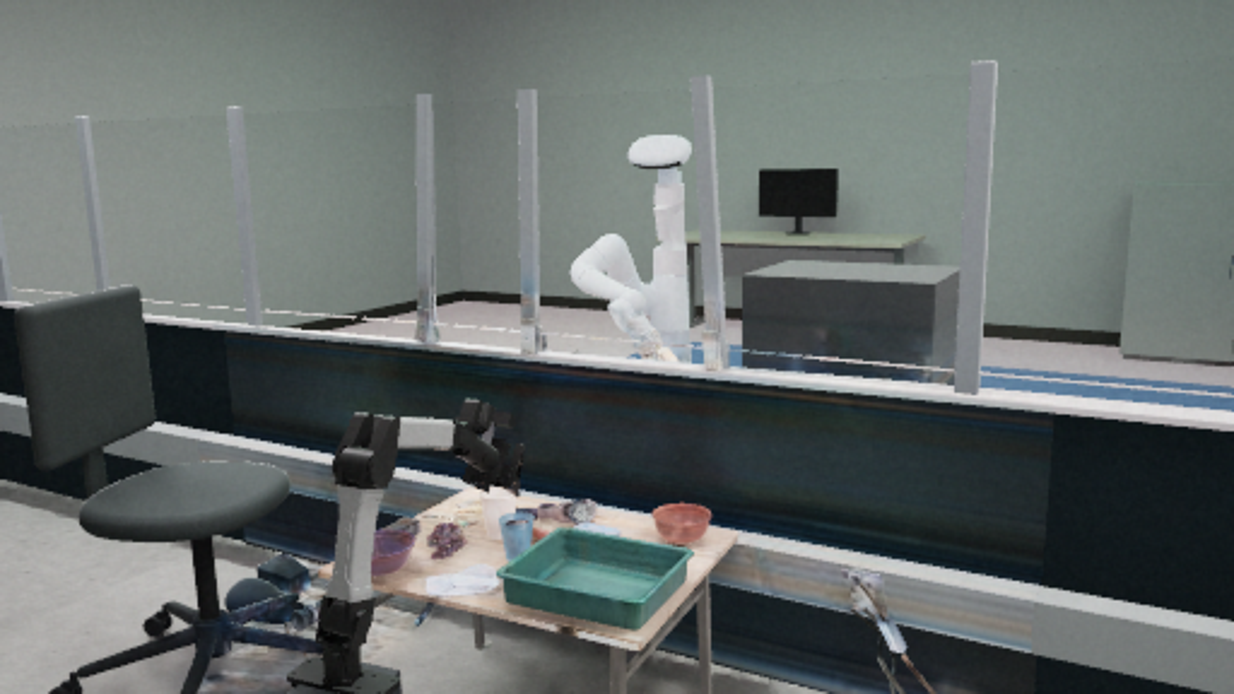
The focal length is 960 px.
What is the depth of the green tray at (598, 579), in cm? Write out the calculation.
Actual span ~ 35.2 cm
Opposite edges: (508, 562), (676, 592)
Span in the image = sqrt((676 - 508)**2 + (592 - 562)**2) = 171 px
Distance = focal length * actual span / span in the image = 960 * 35.2 / 171 = 197.6 cm
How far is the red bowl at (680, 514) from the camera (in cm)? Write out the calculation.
Actual span ~ 12.1 cm
Opposite edges: (655, 524), (707, 524)
Span in the image = 707 - 655 = 52 px
Distance = focal length * actual span / span in the image = 960 * 12.1 / 52 = 223.4 cm
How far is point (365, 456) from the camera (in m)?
1.663
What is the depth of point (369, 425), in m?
1.724
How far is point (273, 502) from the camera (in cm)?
243.8
